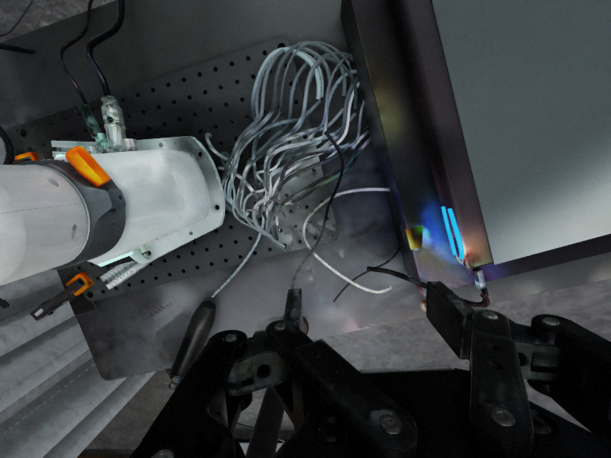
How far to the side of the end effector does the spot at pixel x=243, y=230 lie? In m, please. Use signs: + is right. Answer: -0.130
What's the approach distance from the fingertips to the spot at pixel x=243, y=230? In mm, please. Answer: 308
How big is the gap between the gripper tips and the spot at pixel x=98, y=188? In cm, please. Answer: 30.3
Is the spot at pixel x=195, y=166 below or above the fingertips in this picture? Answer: Above.
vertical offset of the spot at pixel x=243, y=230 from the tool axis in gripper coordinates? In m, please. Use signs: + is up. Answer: -0.027
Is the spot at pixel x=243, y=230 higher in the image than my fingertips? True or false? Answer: True.
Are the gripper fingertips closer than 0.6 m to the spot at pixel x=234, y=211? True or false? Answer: True.
